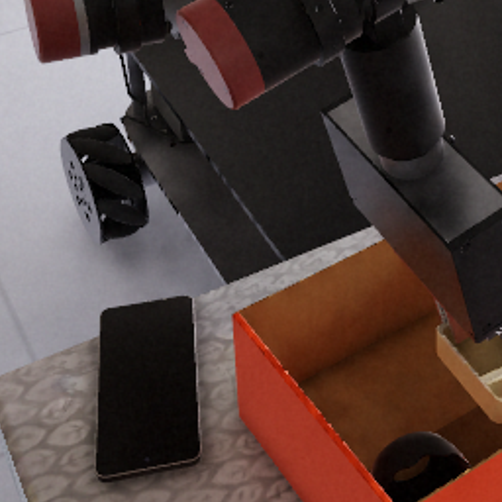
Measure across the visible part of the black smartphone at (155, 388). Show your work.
Physical size ≈ 7.2 cm
Opposite edges: (98, 391), (197, 386)
Size in the image = √((197 − 98)² + (391 − 386)²) = 99 px
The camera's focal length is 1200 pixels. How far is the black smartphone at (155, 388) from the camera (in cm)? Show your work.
Depth = focal length × physical size ÷ size in the image = 1200 × 7.2 ÷ 99 = 87.3 cm
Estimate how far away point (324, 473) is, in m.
0.749
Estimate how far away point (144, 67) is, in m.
1.367
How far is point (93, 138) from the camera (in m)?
1.517
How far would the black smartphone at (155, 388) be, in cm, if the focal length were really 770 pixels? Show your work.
Depth = focal length × physical size ÷ size in the image = 770 × 7.2 ÷ 99 = 56.0 cm
